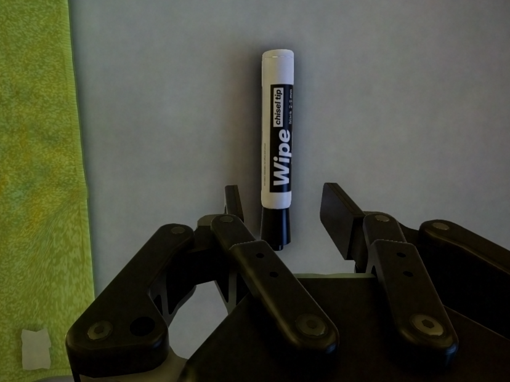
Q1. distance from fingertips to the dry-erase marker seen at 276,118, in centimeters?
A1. 5.0

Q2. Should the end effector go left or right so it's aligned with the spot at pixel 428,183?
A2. right

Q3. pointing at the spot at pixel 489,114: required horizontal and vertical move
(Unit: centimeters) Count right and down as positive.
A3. [+14.1, -3.4]

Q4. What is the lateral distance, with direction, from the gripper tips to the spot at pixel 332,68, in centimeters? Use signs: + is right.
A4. +4.0

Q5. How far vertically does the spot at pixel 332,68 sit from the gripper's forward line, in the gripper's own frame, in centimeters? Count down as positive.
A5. -6.0

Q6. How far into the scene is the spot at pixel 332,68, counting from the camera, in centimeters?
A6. 20.4

